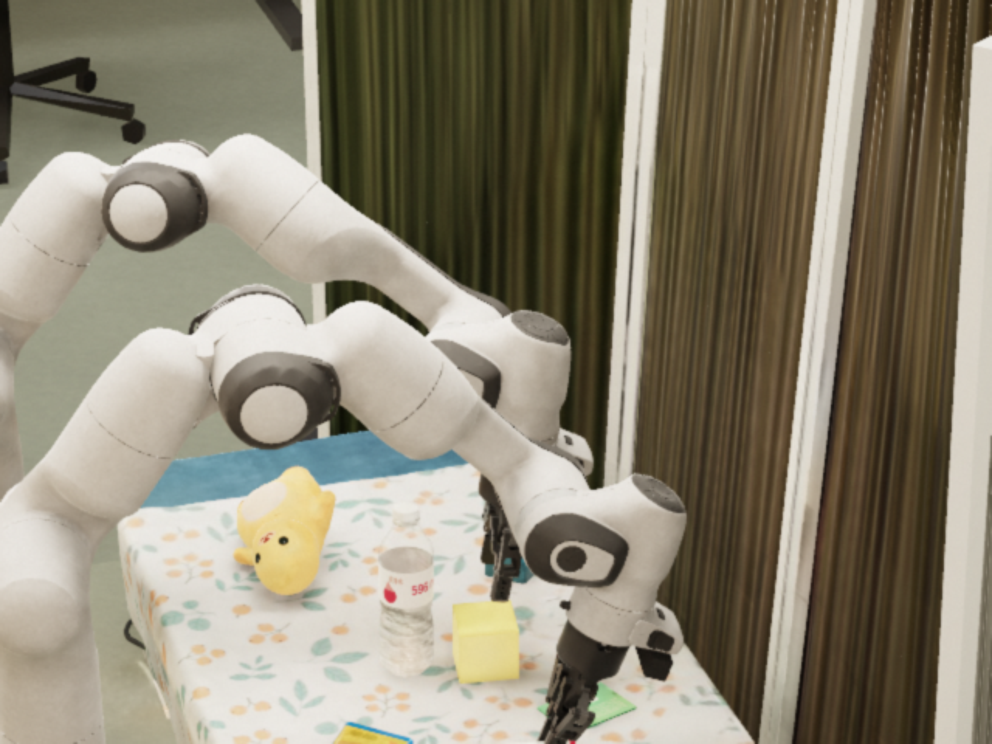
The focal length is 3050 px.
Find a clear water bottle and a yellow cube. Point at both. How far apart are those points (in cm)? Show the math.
Clear water bottle: at (405, 560), depth: about 354.8 cm
Yellow cube: at (479, 628), depth: about 359.2 cm
Offset across the image: about 12.0 cm
Depth offset = 359.2 - 354.8 = 4.4 cm
Distance = sqrt(offset across the image^2 + depth offset^2) = sqrt(12.0^2 + 4.4^2) = 12.8 cm
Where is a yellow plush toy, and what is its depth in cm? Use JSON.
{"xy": [278, 520], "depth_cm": 378.6}
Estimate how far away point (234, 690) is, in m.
3.603
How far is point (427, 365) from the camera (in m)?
3.119
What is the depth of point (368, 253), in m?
3.525
